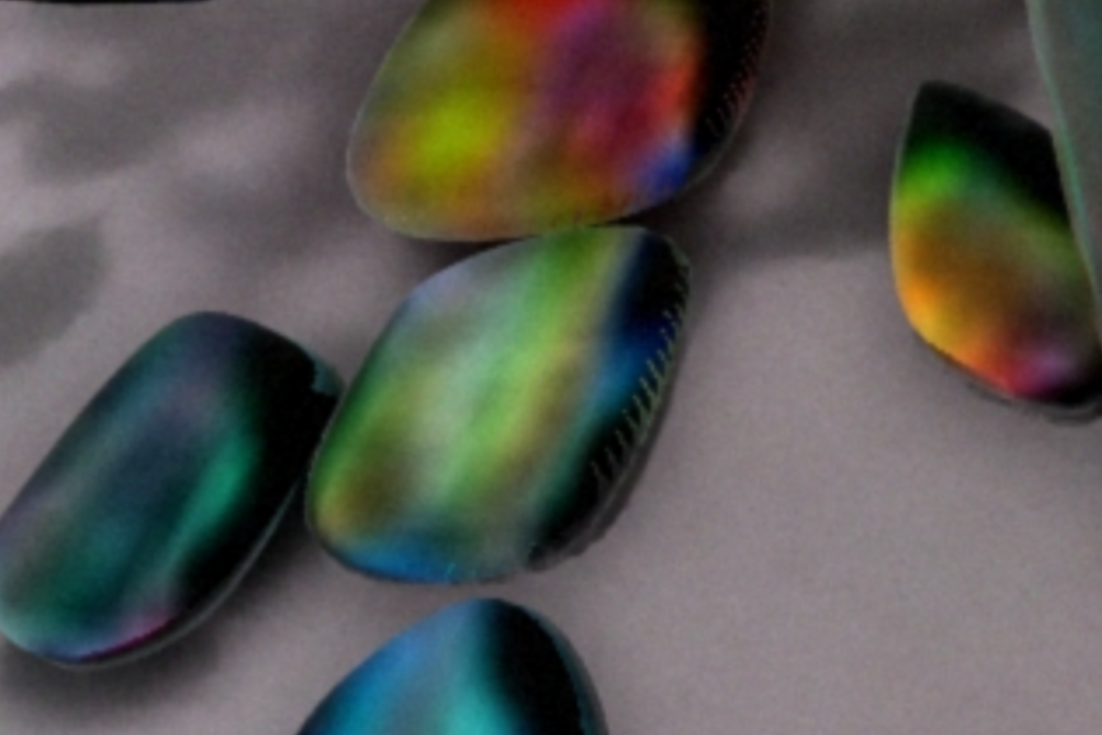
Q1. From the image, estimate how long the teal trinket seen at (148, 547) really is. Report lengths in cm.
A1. 4.2

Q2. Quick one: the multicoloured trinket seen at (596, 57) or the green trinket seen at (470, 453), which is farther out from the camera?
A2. multicoloured trinket

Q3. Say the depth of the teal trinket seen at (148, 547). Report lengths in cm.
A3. 24.8

